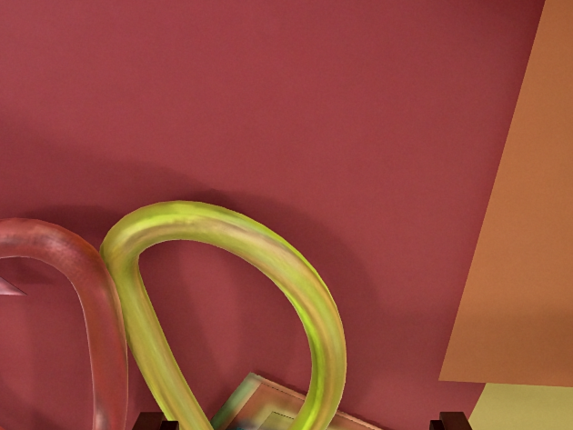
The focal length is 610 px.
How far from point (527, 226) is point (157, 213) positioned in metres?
0.086

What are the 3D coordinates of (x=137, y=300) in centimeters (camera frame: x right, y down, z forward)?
(-3.5, 2.0, 14.2)

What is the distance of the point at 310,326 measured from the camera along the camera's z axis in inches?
5.54

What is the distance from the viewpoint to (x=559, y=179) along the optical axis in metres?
0.137

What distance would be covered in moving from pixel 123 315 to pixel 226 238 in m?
0.034

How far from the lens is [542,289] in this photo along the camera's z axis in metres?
0.153

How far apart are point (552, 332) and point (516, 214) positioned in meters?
0.040

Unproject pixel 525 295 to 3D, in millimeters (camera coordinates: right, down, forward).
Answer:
(61, 21, 154)

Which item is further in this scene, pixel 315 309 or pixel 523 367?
pixel 523 367

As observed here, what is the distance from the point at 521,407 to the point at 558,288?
4.4 centimetres

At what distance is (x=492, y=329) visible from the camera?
15.9 centimetres

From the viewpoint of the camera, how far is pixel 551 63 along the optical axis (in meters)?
0.124

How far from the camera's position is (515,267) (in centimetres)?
14.9

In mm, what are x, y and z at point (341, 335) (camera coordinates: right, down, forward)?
(13, 29, 144)

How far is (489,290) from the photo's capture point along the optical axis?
15.3 cm

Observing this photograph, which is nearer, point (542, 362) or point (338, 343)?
point (338, 343)

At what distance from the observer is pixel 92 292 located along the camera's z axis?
13.4cm

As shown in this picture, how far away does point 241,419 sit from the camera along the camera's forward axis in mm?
174

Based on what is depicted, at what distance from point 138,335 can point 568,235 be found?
10.6cm

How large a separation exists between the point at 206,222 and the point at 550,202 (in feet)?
0.261

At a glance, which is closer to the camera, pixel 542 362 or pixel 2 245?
pixel 2 245
